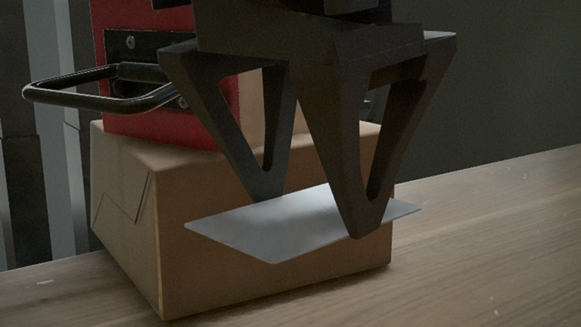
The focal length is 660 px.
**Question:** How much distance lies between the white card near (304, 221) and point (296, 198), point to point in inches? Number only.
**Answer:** 1.2

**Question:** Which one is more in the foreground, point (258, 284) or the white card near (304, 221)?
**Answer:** white card near (304, 221)

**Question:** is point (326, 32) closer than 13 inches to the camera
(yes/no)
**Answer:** Yes

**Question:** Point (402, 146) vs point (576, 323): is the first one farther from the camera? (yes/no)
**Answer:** No

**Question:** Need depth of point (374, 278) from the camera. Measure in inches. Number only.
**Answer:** 16.4

